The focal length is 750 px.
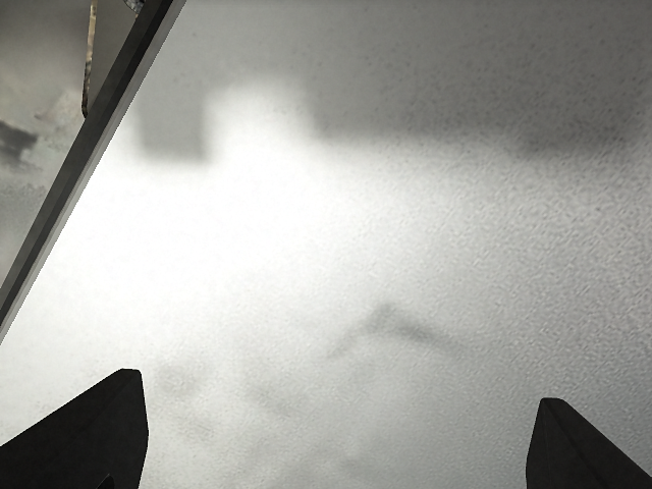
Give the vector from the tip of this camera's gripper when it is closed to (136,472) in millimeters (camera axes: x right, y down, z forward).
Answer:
(-28, 7, -2)

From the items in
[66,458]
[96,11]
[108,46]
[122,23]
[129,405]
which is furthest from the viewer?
[122,23]

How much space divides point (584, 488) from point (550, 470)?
0.013 meters

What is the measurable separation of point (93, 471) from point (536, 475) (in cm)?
5.8

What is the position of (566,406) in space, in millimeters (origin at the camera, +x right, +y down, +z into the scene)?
(31, 21, 98)

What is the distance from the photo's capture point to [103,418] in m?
0.090

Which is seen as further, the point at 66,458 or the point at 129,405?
the point at 129,405

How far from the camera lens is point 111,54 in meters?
0.799

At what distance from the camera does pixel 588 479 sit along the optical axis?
8.2 centimetres

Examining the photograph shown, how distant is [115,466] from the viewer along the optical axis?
0.316 feet

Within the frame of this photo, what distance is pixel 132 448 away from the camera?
0.104 meters

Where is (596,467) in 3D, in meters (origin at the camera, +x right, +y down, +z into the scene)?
(0.029, 0.024, 0.081)

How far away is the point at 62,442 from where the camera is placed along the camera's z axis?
0.263 ft

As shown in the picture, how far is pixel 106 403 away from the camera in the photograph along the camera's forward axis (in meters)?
0.092

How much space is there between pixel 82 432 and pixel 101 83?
0.740 metres

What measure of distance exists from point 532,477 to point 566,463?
17 mm

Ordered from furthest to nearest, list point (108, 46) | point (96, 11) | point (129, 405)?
point (108, 46) → point (96, 11) → point (129, 405)

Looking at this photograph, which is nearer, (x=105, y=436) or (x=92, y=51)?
(x=105, y=436)

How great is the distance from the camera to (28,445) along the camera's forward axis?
0.079 m

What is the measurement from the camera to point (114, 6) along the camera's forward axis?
2.495 ft

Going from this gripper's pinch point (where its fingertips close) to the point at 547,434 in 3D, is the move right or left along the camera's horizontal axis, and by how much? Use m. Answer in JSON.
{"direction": "right", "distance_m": 0.027}

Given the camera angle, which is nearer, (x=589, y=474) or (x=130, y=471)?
(x=589, y=474)

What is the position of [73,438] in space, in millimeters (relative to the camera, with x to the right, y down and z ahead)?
(-27, 21, 82)

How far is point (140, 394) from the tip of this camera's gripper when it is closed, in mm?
28

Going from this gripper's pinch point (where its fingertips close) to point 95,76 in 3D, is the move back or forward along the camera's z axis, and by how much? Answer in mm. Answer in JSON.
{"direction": "forward", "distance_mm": 623}
